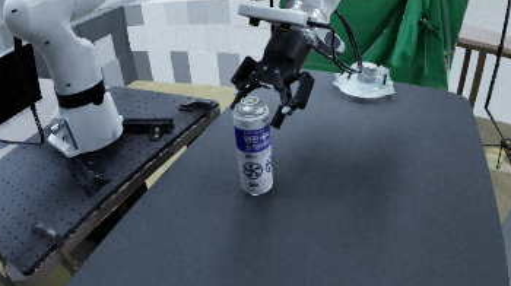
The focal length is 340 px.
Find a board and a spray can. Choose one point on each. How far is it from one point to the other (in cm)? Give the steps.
Board: at (386, 92), depth ≈ 94.1 cm
Spray can: at (259, 149), depth ≈ 57.5 cm
Gap in the image plane ≈ 39.1 cm
Depth gap = 94.1 - 57.5 = 36.6 cm
Straight-line distance = √(gap in the image plane² + depth gap²) = √(39.1² + 36.6²) = 53.6 cm
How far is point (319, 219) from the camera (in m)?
0.585
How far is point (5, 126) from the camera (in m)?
0.931
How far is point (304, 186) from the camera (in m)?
0.657
